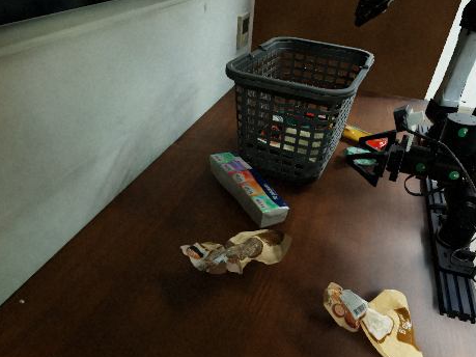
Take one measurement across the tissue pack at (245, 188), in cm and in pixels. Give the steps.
Real size ≈ 8.0 cm
Edges: (235, 198), (260, 176)
Apparent size = √((260 − 235)² + (198 − 176)²) = 33 px
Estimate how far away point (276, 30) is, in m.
1.655
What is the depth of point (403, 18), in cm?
149.6
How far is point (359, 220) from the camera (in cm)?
91.7
